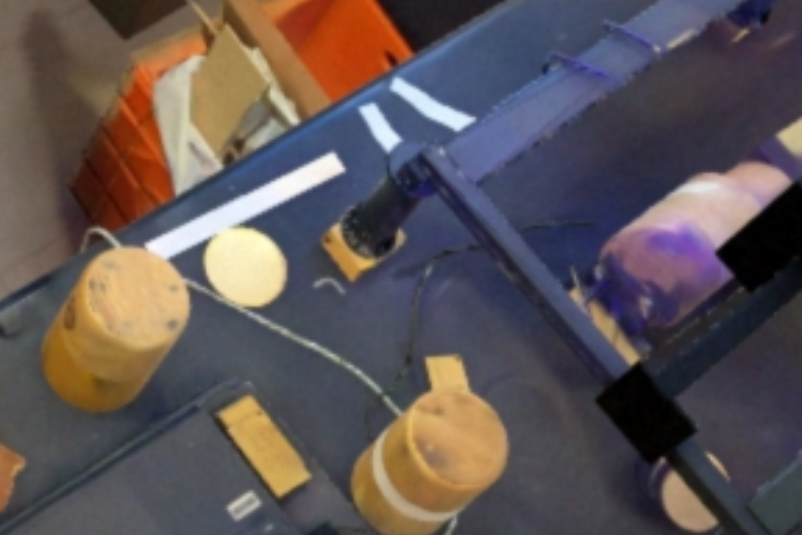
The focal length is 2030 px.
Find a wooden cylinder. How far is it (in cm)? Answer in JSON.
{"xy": [226, 257], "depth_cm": 169.5}
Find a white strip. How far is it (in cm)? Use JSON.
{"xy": [215, 218], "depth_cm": 171.1}
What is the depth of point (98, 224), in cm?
259.6
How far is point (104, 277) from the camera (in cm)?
150.2
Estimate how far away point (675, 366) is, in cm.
149.3
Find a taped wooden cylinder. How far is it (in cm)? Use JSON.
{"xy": [455, 424], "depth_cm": 154.7}
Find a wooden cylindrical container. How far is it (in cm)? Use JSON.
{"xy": [57, 358], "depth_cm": 155.8}
